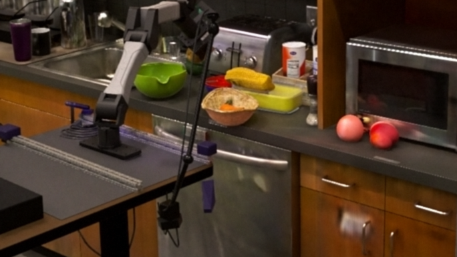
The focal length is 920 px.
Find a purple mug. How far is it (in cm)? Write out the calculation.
Pixel: (20, 31)
Endpoints: (20, 19), (21, 61)
Span in the image = √((21 - 20)² + (61 - 19)²) = 42 px
Physical span ≈ 17.2 cm
Depth = focal length × physical span / span in the image = 920 × 17.2 / 42 = 376.8 cm
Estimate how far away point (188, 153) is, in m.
2.16
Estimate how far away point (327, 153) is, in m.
2.66
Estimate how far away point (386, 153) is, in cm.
260.3
